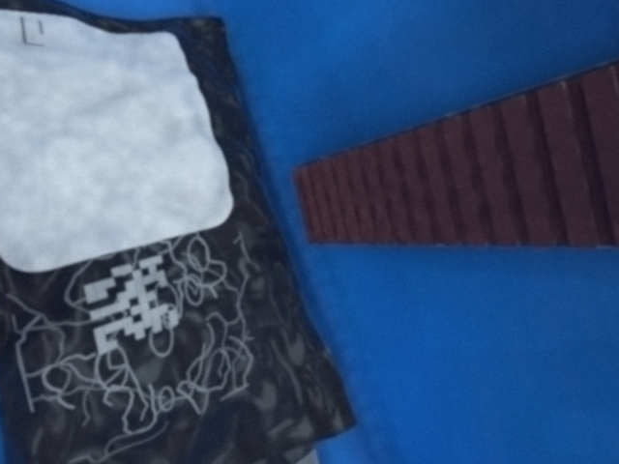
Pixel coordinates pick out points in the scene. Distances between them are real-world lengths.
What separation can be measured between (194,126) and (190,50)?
0.030 meters

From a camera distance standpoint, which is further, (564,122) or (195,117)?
(195,117)

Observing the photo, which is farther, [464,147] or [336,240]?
[336,240]

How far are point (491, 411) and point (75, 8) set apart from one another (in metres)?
0.157

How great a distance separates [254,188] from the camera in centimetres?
8.6

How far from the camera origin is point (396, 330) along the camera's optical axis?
113 millimetres

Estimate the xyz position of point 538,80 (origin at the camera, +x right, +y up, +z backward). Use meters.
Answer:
(0.040, 0.029, -0.070)

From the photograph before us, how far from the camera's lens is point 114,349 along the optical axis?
0.057 metres

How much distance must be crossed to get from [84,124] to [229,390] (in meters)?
0.069

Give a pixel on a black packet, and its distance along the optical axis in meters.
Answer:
(176, 322), 0.064 meters

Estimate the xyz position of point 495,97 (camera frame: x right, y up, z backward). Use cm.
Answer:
(3.5, 2.8, -7.4)

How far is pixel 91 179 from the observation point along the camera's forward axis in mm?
56

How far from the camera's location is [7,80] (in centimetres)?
5.0

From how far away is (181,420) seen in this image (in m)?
0.069

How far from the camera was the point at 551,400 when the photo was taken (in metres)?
0.096

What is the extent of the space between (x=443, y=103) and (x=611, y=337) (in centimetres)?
5.8

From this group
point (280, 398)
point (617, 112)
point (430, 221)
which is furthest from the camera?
point (280, 398)

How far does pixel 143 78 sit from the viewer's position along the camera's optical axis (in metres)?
0.067
